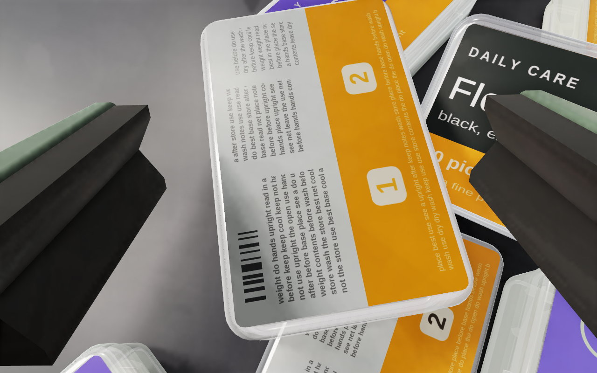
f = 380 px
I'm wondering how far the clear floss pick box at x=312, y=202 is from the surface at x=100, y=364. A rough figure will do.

Around 3 inches.

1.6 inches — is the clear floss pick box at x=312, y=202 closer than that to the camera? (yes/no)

No

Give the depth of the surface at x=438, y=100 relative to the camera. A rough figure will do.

It's 5 inches away.

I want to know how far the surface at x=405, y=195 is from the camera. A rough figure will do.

About 3 inches.

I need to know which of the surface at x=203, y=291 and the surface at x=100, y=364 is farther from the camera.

It's the surface at x=203, y=291.

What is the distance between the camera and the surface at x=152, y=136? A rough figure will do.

The surface at x=152, y=136 sits about 6 inches away.

